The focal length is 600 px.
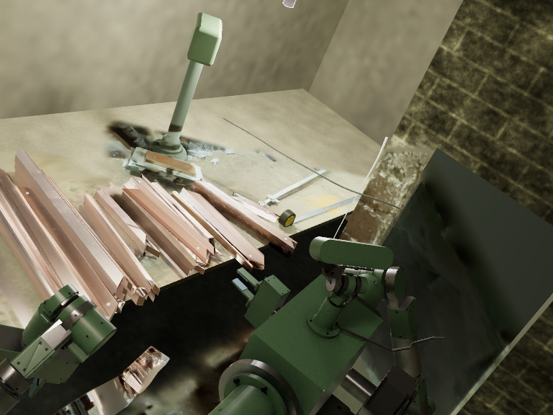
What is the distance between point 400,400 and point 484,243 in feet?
2.938

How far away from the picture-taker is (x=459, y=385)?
1.961 metres

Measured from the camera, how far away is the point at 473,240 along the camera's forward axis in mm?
1847

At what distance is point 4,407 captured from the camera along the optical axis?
2.588ft

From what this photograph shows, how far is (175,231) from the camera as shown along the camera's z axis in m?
1.773

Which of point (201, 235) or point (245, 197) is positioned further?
point (245, 197)

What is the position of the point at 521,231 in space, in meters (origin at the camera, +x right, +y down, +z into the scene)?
(0.723, 0.071, 1.755)

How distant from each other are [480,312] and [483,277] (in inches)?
4.50

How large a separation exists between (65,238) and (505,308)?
1312 millimetres

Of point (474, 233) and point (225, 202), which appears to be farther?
point (225, 202)

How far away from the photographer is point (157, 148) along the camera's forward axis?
7.269 feet

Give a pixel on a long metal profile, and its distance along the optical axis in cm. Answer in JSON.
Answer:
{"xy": [132, 263], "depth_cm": 165.4}

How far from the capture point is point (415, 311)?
1483 millimetres

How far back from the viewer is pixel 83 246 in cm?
159.2

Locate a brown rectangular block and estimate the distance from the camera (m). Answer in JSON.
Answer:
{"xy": [189, 168], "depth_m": 2.172}

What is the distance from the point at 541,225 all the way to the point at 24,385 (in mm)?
1447

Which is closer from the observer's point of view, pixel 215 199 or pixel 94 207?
pixel 94 207

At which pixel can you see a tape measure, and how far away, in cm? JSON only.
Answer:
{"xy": [286, 220], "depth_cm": 212.6}

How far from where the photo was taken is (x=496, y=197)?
178.2 cm

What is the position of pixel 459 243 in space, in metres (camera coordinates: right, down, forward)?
(0.577, 0.115, 1.876)
